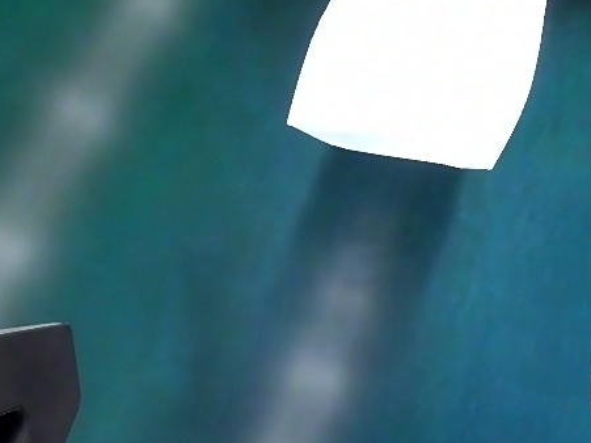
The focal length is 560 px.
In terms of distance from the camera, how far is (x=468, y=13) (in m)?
0.134

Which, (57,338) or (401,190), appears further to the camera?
(401,190)

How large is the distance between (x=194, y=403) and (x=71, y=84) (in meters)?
0.151

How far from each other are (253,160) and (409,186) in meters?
0.068

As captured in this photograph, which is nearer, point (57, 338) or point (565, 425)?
point (57, 338)

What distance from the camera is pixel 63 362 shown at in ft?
0.280

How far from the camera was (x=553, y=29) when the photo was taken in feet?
0.857

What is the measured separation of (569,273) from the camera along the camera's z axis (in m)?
0.223

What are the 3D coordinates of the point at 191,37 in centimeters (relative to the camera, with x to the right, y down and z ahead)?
(-4.8, -8.6, 26.5)

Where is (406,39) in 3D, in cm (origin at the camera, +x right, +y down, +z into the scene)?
(2.7, -4.3, 13.2)

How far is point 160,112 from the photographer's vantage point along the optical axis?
253mm

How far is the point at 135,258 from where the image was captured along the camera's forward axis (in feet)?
0.759

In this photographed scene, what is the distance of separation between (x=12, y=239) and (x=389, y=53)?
17.8 centimetres

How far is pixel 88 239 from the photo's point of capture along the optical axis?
0.235 metres

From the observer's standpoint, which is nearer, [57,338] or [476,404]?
[57,338]

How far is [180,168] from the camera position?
24.4 centimetres

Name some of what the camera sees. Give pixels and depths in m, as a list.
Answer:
- white packet (427,42): 0.132 m

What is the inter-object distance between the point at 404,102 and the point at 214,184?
0.418 feet
